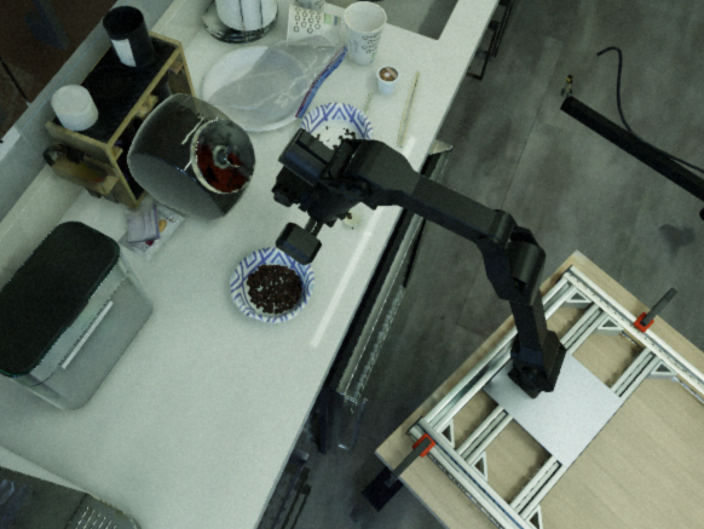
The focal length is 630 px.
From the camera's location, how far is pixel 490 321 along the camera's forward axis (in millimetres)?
2082

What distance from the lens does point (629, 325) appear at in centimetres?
123.4

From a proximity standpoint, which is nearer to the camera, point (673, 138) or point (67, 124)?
point (67, 124)

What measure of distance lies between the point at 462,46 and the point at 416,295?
2.947 feet

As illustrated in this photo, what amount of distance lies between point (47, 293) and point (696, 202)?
2228 millimetres

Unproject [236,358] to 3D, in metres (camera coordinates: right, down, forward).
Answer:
(-0.205, 0.167, 1.109)

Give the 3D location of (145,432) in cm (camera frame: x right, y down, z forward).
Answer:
(-34.6, 28.2, 104.8)

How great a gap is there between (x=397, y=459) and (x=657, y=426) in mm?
499

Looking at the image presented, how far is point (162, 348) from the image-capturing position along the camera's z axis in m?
1.113

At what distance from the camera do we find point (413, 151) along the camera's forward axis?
1.318 metres

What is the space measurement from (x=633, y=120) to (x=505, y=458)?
1812 millimetres

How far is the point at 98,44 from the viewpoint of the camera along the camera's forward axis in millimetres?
1160

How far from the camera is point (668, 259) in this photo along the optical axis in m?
2.209

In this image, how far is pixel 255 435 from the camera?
3.455 ft

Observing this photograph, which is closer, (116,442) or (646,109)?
(116,442)

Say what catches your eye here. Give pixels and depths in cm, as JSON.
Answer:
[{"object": "metal bin", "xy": [53, 346], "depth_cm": 88.9}, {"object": "black cylinder", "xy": [125, 36], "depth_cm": 106.6}, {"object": "clear zip bag", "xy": [284, 91], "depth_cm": 127.7}, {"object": "white plate", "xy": [219, 70], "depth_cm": 137.5}, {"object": "appliance door", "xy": [350, 363], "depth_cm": 116.7}]

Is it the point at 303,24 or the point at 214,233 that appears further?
the point at 303,24

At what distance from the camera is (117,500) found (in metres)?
1.000
